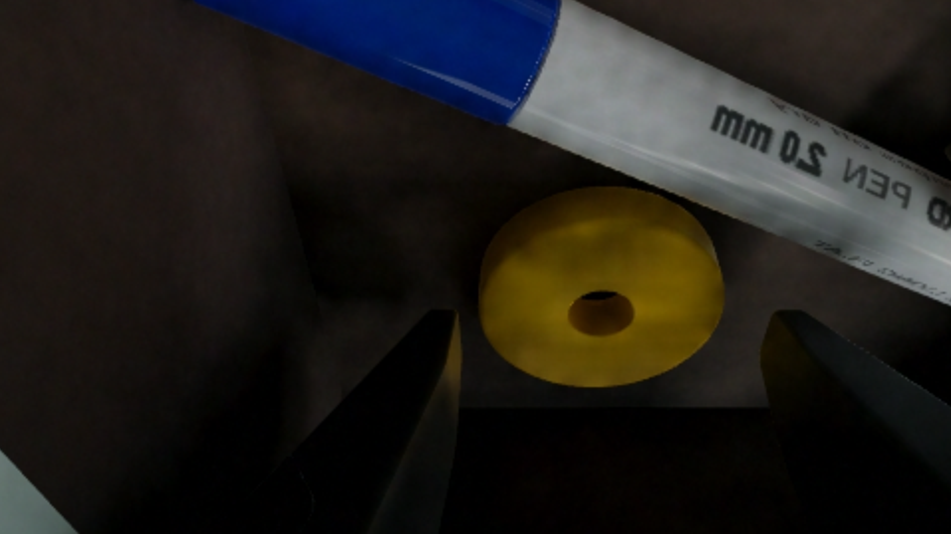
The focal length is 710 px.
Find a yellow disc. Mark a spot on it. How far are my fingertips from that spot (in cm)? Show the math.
Where the fingertips would meet: at (613, 326), depth ≈ 10.3 cm
Yellow disc: at (570, 229), depth ≈ 9.4 cm
Ahead = object depth − fingertip depth = 9.4 − 10.3 = -0.9 cm
Right of the fingertips ≈ -0.7 cm
Down from the fingertips ≈ -1.3 cm
Total distance = √(ahead² + right² + down²) = √((-0.9)² + (-0.7)² + (-1.3)²) = 1.7 cm
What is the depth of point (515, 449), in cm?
12.9
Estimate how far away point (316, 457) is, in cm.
6.8
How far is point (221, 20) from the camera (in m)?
0.077
